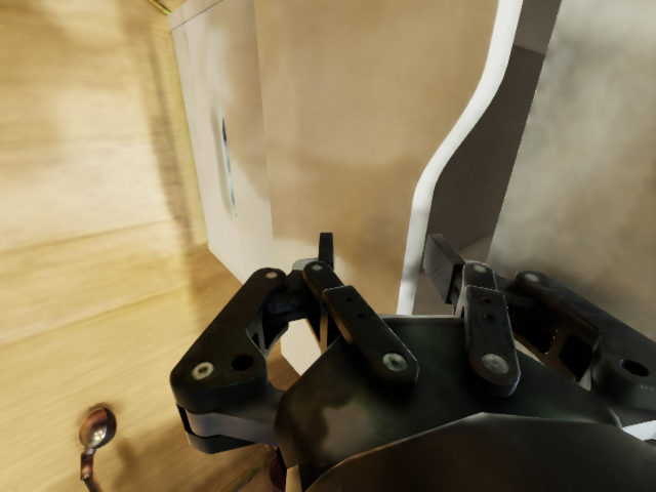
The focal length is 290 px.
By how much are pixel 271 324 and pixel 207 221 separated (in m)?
0.447

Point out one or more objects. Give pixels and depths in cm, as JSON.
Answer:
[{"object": "drawer", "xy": [200, 113], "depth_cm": 40.3}]

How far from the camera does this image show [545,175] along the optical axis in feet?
0.388

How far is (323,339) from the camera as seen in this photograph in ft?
0.358

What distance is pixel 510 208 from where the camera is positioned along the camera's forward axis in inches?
5.18

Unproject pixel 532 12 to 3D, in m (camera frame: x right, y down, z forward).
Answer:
(0.172, -0.196, 0.247)

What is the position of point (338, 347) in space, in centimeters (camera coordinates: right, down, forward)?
(0.3, 3.0, 8.6)

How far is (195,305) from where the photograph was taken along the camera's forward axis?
0.600m

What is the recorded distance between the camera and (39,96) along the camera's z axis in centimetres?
36.2

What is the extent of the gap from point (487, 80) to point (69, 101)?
497mm

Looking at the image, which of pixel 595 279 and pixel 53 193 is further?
pixel 53 193

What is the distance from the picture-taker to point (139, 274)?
510mm

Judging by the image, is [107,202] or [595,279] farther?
[107,202]

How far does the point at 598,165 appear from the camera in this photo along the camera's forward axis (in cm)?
10.5

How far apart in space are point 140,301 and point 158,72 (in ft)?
1.239

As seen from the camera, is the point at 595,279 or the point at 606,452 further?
the point at 595,279

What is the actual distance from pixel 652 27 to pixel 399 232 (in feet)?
0.330

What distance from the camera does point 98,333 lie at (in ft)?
1.645
